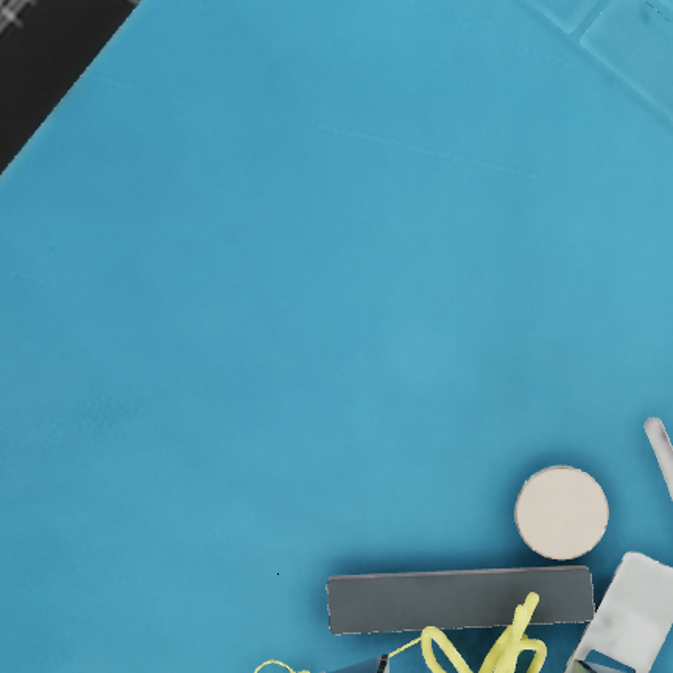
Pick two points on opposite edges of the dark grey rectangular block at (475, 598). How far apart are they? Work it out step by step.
Actual size ≈ 4.9 cm
Opposite edges: (328, 605), (593, 594)
Size in pixels = sqrt((593 - 328)^2 + (605 - 594)^2) = 265 px
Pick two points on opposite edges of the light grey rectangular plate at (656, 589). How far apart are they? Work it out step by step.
Actual size ≈ 1.4 cm
Opposite edges: (595, 609), (663, 643)
Size in pixels = sqrt((663 - 595)^2 + (643 - 609)^2) = 76 px
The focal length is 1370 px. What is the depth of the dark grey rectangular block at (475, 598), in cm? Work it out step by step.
Distance = focal length * actual size / size in pixels = 1370 * 4.9 / 265 = 25.3 cm
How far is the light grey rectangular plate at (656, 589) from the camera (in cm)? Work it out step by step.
Distance = focal length * actual size / size in pixels = 1370 * 1.4 / 76 = 25.2 cm
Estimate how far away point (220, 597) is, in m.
0.260
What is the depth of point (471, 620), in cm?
25.4
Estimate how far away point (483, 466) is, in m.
0.258
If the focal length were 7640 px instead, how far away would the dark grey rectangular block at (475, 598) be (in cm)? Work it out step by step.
Distance = focal length * actual size / size in pixels = 7640 * 4.9 / 265 = 141.3 cm
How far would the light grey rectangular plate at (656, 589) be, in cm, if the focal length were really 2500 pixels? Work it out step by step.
Distance = focal length * actual size / size in pixels = 2500 * 1.4 / 76 = 46.1 cm
